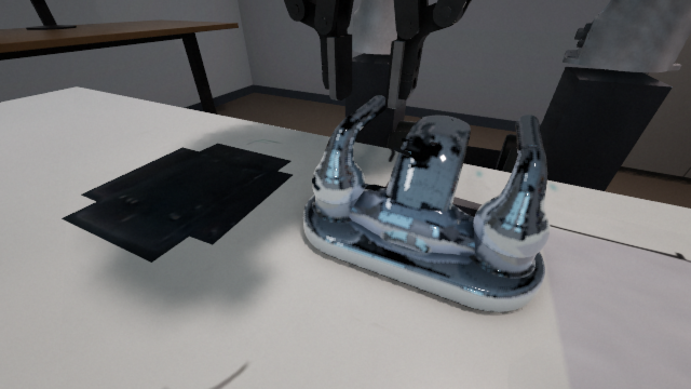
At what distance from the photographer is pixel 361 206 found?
0.167 m

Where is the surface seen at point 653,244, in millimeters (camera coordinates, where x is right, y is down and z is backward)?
(193, 31, -174)

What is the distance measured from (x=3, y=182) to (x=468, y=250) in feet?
1.200

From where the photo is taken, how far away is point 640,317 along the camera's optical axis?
13.4cm

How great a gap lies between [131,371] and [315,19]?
0.638ft

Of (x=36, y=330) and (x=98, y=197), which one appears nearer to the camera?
(x=36, y=330)

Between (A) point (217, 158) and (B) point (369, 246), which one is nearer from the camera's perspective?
(B) point (369, 246)

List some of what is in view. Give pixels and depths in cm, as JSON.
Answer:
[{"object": "chrome faucet", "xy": [414, 242], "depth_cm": 15.1}]

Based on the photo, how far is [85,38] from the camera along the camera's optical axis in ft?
3.792

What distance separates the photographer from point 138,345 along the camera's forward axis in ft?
0.405

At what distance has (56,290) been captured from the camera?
0.482 feet

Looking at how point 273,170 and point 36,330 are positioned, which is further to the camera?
point 273,170

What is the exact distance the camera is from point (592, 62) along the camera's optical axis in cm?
54.2

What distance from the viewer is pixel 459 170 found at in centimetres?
15.6

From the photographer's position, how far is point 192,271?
6.18 inches

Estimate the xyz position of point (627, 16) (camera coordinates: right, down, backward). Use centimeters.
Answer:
(50.0, -31.4, -49.1)

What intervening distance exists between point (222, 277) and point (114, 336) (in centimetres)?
5.0

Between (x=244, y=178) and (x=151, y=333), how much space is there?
5.29 inches
